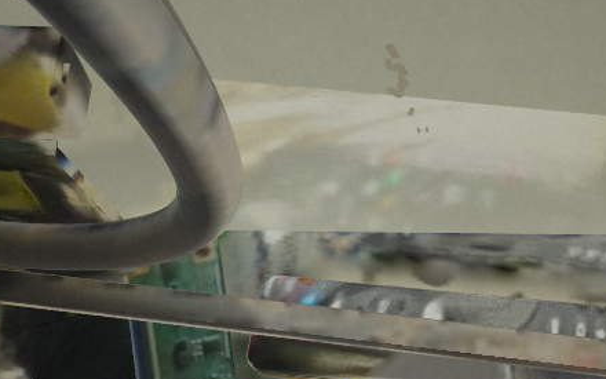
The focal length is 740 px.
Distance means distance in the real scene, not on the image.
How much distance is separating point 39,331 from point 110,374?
0.031 metres

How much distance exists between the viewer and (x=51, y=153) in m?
0.213

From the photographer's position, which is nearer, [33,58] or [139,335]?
[33,58]

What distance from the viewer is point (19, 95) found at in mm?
152

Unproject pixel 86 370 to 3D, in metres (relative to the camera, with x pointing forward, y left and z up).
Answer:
(0.282, 0.081, -0.068)

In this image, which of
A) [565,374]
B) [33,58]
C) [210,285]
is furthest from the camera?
[210,285]

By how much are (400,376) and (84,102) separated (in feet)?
0.481

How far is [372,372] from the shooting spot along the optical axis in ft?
0.844

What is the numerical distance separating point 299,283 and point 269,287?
0.011m

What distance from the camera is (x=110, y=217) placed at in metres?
0.248

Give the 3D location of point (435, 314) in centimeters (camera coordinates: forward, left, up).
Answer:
(26.2, -4.7, -4.5)

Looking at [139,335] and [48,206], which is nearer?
[48,206]

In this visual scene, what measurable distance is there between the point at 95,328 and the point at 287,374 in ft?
0.243

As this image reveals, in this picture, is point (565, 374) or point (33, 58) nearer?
point (33, 58)

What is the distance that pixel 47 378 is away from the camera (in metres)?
0.282

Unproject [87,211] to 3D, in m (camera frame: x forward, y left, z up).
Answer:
(0.247, 0.070, -0.007)

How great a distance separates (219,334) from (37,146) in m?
0.102

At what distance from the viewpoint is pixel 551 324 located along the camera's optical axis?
25.7cm

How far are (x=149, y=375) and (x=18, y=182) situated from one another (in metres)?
0.086

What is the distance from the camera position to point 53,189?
0.239 meters

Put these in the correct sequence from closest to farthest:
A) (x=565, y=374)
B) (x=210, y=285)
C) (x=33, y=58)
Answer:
(x=33, y=58)
(x=565, y=374)
(x=210, y=285)

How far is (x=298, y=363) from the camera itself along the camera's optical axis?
261mm

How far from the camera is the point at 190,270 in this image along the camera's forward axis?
27.6 centimetres
